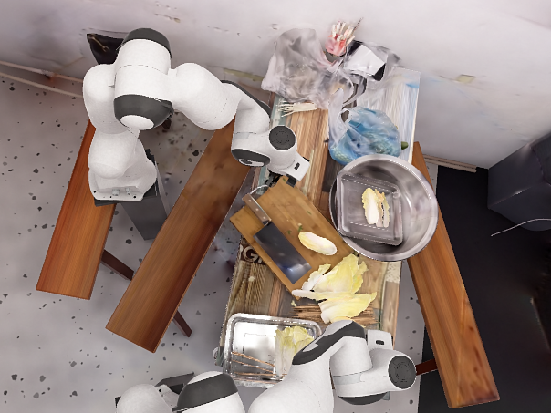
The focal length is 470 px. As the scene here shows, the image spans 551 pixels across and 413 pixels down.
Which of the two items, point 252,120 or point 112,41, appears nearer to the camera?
point 252,120

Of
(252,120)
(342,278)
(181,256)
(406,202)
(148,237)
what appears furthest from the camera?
(148,237)

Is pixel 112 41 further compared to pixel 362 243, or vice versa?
pixel 112 41

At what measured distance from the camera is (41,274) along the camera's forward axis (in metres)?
1.71

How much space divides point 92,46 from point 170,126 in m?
0.56

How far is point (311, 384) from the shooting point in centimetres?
88.9

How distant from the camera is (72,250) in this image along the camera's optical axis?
5.725ft

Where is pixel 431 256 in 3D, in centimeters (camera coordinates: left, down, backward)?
(-62.5, 20.0, -193.2)

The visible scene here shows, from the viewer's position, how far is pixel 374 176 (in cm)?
169.3

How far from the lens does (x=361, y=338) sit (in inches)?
43.06

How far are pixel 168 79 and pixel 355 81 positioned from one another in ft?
3.29

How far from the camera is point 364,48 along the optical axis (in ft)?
5.69

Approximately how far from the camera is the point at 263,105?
127.6 centimetres

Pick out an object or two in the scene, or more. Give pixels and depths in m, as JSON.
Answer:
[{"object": "clear plastic bag", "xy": [311, 79], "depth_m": 1.682}, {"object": "wooden bench", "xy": [166, 260], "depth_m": 1.794}, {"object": "rectangular tray", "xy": [348, 197], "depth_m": 1.566}]

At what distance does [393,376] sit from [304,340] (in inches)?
16.41

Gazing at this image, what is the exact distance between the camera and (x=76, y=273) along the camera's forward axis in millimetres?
1724

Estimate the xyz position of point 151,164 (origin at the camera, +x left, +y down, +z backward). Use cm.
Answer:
(41.4, -14.1, -155.5)

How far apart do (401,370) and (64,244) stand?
1.30 metres
